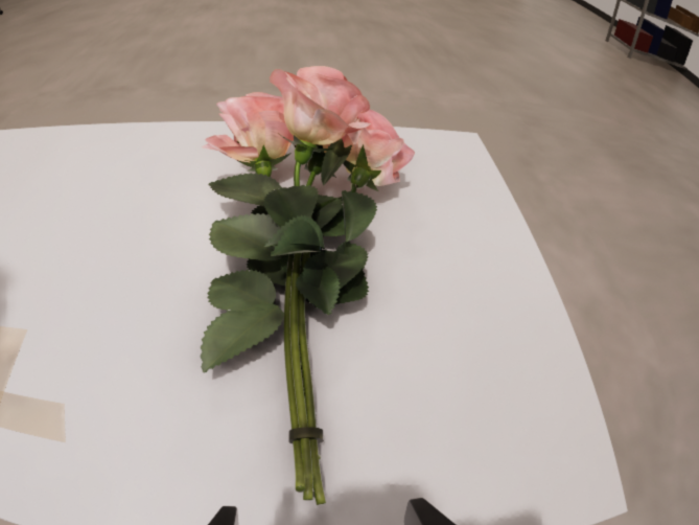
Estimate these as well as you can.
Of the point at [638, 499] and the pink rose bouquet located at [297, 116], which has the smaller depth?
the pink rose bouquet located at [297, 116]

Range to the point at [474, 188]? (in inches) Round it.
15 in

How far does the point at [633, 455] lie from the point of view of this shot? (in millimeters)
952 mm

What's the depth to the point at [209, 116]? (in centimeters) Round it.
177 cm

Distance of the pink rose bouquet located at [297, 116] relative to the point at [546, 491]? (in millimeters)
289 mm

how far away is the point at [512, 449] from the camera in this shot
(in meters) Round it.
0.23 m

